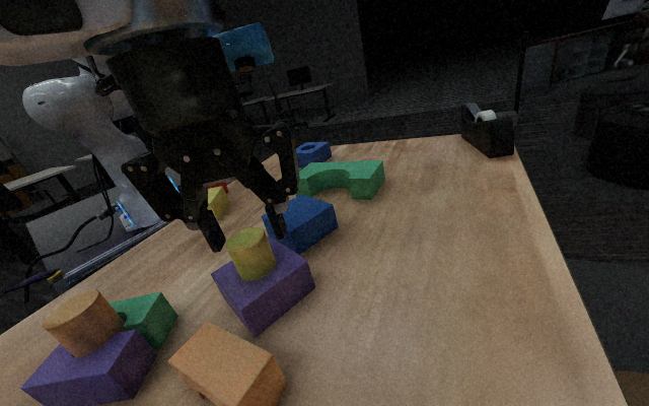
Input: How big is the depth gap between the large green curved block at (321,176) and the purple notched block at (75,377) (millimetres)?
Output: 279 millimetres
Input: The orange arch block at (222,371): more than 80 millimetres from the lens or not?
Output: Yes
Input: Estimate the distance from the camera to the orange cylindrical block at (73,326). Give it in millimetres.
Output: 207 millimetres
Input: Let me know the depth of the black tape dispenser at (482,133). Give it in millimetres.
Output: 471 millimetres
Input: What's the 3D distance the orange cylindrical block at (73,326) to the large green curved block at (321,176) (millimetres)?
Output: 365 millimetres
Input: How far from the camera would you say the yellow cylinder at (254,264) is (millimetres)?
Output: 248 millimetres
